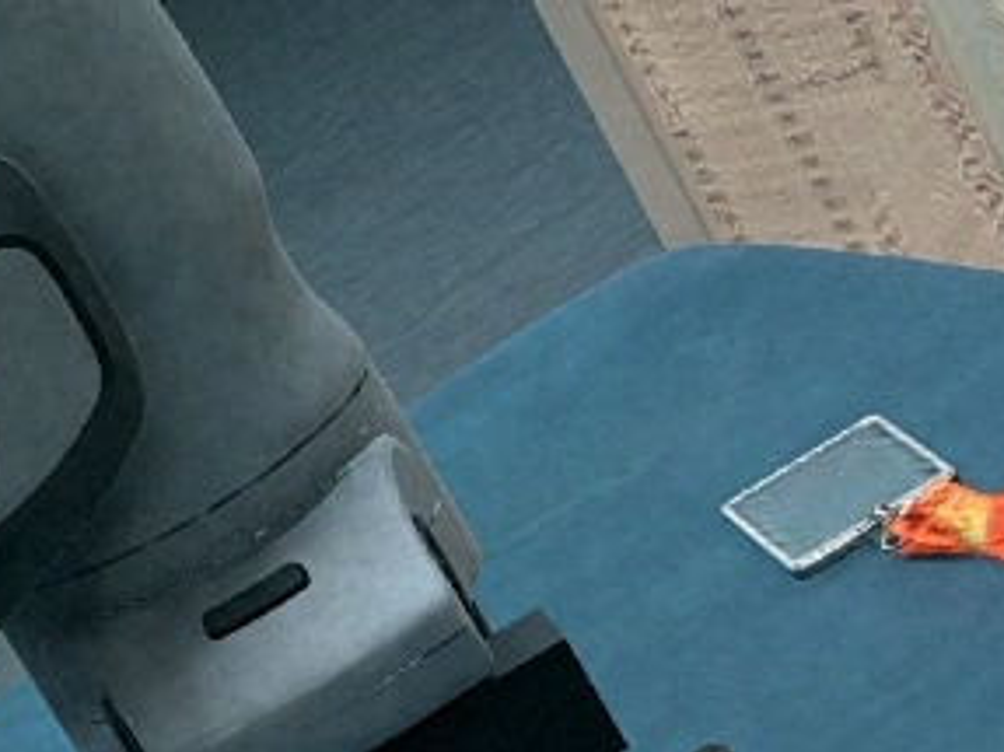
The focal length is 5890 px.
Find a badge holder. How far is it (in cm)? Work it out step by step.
Position in the image: (855, 463)
Edges: (766, 553), (930, 453)
Span in the image = sqrt((930 - 766)^2 + (553 - 453)^2) = 192 px
Physical span: about 5.6 cm
Distance from the camera = focal length * physical span / span in the image = 5890 * 5.6 / 192 = 171.8 cm
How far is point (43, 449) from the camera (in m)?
1.048
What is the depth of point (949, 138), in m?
2.412
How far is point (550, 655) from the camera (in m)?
1.087
